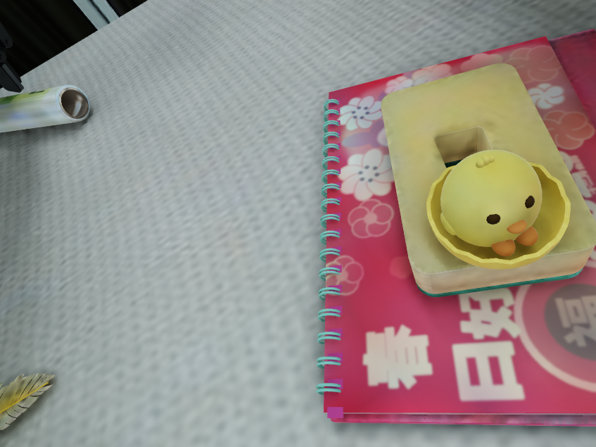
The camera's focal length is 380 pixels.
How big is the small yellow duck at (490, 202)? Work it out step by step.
Physical size ~ 3.5 cm
Endpoints: (486, 246), (496, 150)
Apparent size = sqrt((496 - 486)**2 + (246 - 150)**2) = 97 px
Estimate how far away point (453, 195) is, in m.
0.131
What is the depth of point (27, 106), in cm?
39.3
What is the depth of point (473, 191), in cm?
12.5
